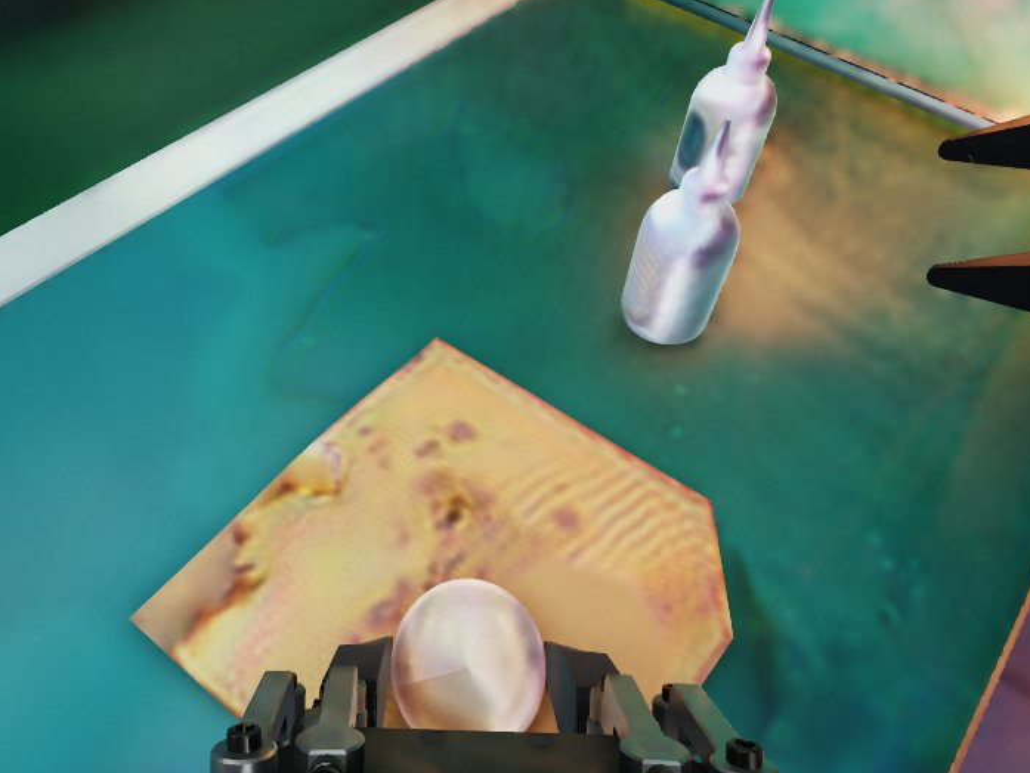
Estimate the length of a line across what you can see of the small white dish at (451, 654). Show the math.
Real size ≈ 4.6 cm
Opposite edges: (391, 655), (544, 655)
Size in pixels = 544 - 391 = 153 px
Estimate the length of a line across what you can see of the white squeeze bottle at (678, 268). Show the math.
Real size ≈ 3.8 cm
Opposite edges: (632, 256), (723, 281)
Size in pixels = sqrt((723 - 632)^2 + (281 - 256)^2) = 94 px
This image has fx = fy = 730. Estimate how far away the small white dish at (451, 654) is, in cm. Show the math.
Distance from the camera = focal length * real size / size in pixels = 730 * 4.6 / 153 = 21.9 cm
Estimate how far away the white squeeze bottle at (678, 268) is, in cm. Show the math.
Distance from the camera = focal length * real size / size in pixels = 730 * 3.8 / 94 = 29.5 cm
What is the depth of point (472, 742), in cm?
13.1
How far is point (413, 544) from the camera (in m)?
0.264
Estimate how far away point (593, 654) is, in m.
0.192
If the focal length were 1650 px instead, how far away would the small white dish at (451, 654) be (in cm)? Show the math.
Distance from the camera = focal length * real size / size in pixels = 1650 * 4.6 / 153 = 49.6 cm
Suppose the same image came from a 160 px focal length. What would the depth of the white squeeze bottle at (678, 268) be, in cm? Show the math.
Distance from the camera = focal length * real size / size in pixels = 160 * 3.8 / 94 = 6.5 cm
